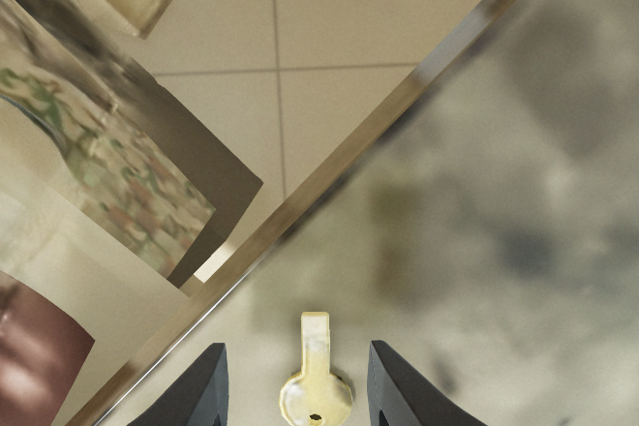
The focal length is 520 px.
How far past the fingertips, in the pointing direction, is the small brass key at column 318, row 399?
Approx. 0.9 cm.
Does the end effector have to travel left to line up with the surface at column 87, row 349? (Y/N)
Y.
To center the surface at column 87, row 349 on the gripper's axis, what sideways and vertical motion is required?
Move the gripper 18.1 cm left and 22.4 cm down.
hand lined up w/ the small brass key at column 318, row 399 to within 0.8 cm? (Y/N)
N.
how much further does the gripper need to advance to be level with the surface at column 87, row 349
27.6 cm or so.
